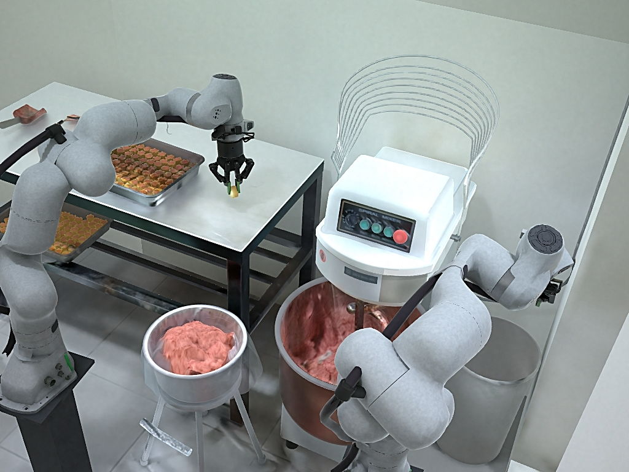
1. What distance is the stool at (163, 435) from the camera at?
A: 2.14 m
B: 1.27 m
A
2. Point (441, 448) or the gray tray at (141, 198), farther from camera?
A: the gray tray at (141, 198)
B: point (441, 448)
B
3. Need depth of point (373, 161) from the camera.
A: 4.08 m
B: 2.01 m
B
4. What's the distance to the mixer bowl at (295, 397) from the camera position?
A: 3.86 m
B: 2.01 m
B
